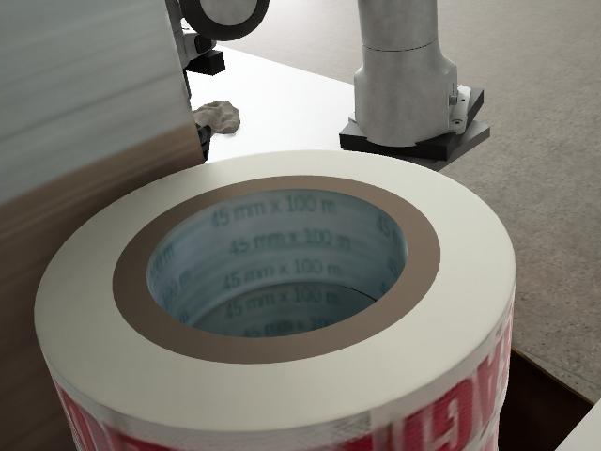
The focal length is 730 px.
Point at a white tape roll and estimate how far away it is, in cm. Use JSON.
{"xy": [181, 260], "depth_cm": 24.2}
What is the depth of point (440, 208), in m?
0.236
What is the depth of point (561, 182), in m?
2.428
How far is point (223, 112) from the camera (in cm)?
124.0
